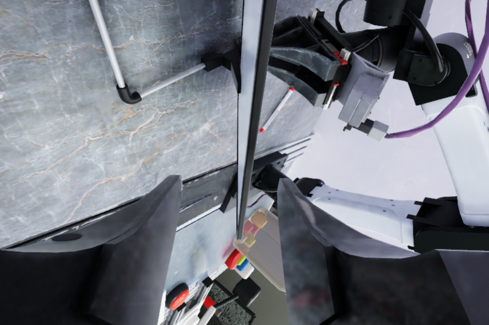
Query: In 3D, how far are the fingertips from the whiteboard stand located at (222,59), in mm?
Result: 226 millimeters
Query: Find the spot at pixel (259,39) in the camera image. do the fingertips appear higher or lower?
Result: Lower
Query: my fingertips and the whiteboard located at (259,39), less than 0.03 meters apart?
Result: No
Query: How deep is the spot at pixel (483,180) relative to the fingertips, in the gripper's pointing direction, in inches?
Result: 4.2 inches
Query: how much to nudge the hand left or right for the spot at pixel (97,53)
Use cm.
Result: Left by 11.4 centimeters
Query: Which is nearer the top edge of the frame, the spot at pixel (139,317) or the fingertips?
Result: The fingertips
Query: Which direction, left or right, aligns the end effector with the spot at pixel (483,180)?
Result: Right
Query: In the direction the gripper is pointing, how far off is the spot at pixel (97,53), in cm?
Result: 13.3 centimeters
